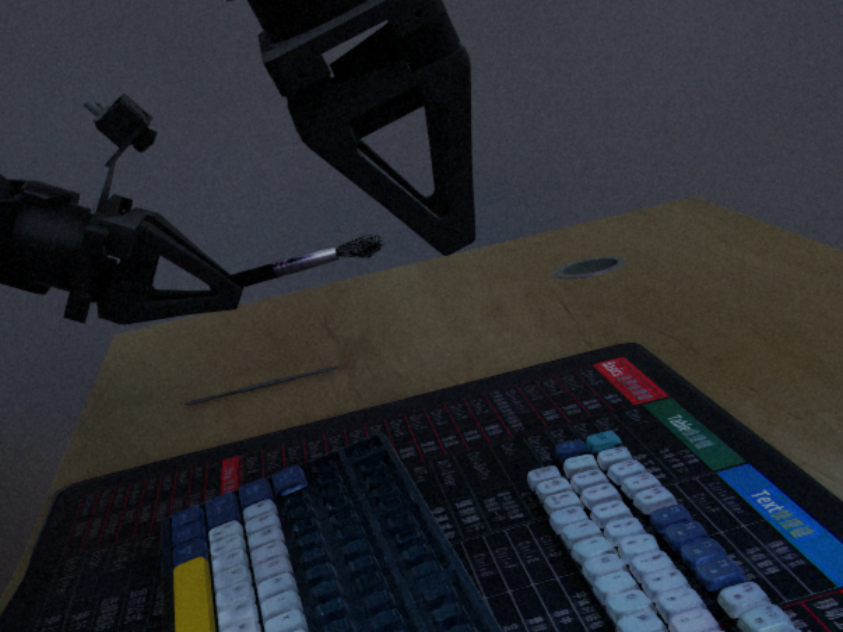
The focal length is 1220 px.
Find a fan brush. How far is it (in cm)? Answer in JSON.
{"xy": [287, 264], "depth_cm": 81.9}
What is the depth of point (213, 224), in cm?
153.1
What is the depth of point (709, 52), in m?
1.593
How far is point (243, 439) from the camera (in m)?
0.812
